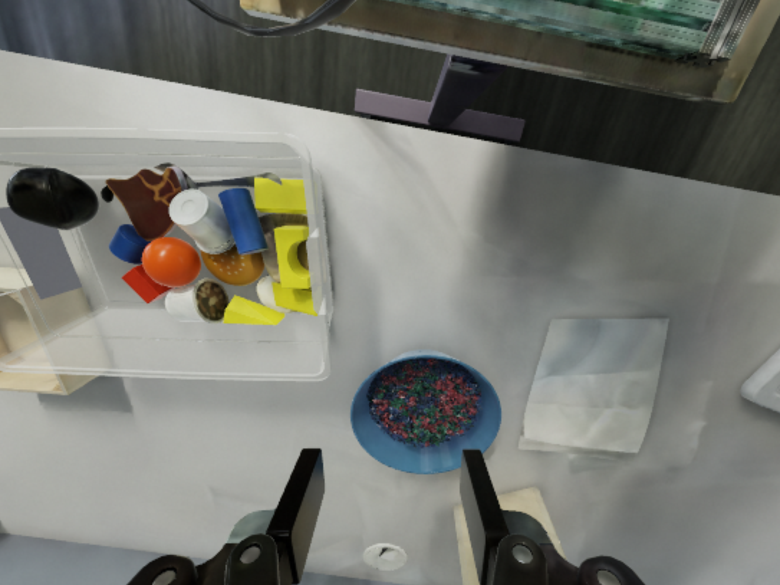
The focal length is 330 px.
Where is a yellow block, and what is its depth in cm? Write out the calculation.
Pixel: (286, 243)
Edges: (291, 225), (293, 288)
Size in pixels = sqrt((293 - 291)^2 + (288 - 225)^2) = 63 px
Actual size: about 6.2 cm
Distance = focal length * actual size / size in pixels = 330 * 6.2 / 63 = 32.5 cm
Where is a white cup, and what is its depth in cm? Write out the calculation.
Pixel: (213, 230)
Edges: (189, 235), (219, 205)
Size in pixels = sqrt((219 - 189)^2 + (235 - 205)^2) = 42 px
Actual size: about 3.9 cm
Distance = focal length * actual size / size in pixels = 330 * 3.9 / 42 = 30.6 cm
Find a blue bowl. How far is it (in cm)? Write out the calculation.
Pixel: (423, 460)
Edges: (366, 452), (483, 376)
Size in pixels = sqrt((483 - 366)^2 + (452 - 376)^2) = 140 px
Actual size: about 17.4 cm
Distance = focal length * actual size / size in pixels = 330 * 17.4 / 140 = 41.0 cm
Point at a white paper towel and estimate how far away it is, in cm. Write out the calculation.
Pixel: (572, 406)
Edges: (535, 373), (654, 395)
Size in pixels = sqrt((654 - 535)^2 + (395 - 373)^2) = 121 px
Actual size: about 16.2 cm
Distance = focal length * actual size / size in pixels = 330 * 16.2 / 121 = 44.2 cm
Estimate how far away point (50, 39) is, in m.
1.133
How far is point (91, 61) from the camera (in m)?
1.156
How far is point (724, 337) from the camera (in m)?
0.394
